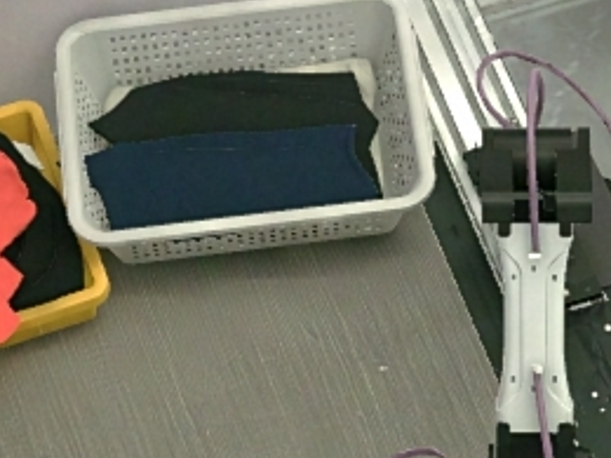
Farther one, the point at (x=529, y=174) or the point at (x=229, y=327)? Answer in a sentence. Answer: That's the point at (x=229, y=327).
does the camera sit more than 6.5 meters from the black garment near (x=252, y=97)
Yes or no? Answer: no
In three-dimensional space, how far apart are the black garment near (x=252, y=97) and the white bin near (x=76, y=76)? Report lengths in meters. Answer in a sentence. Answer: I get 0.18 meters.
Depth comparison between the white bin near (x=76, y=76) and the point at (x=546, y=149): which is farther? Tell me briefly. Answer: the white bin near (x=76, y=76)
